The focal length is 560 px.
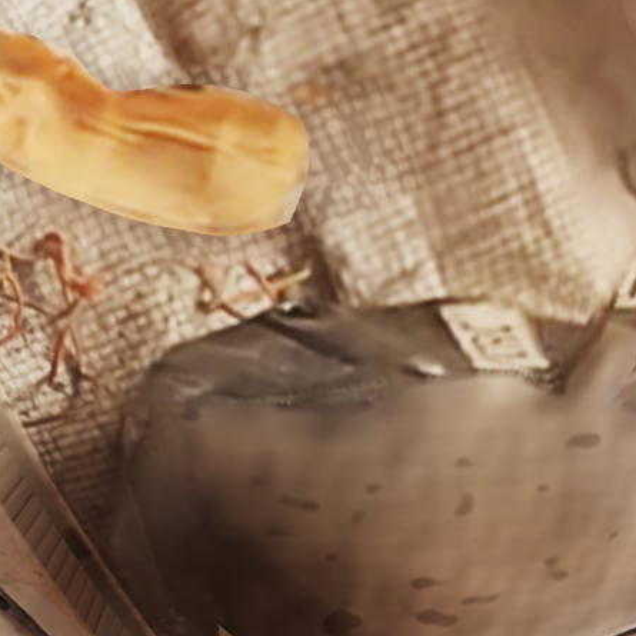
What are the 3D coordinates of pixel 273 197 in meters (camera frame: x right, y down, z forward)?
(-0.008, -0.023, 0.104)

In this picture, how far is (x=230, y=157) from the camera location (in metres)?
0.106

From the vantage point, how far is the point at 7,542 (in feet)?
0.364

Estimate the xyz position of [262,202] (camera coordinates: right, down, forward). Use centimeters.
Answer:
(-1.0, -2.2, 10.5)

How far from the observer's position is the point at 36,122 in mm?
102

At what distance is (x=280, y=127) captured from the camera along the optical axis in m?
0.102

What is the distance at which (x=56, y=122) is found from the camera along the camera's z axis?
102mm

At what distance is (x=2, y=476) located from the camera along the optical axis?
4.45 inches

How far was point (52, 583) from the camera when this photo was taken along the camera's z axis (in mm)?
114

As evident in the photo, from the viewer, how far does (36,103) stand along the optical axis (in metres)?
0.101

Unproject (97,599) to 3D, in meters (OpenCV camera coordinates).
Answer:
(-0.058, 0.076, 0.129)

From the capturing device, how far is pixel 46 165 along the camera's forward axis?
10.2 centimetres
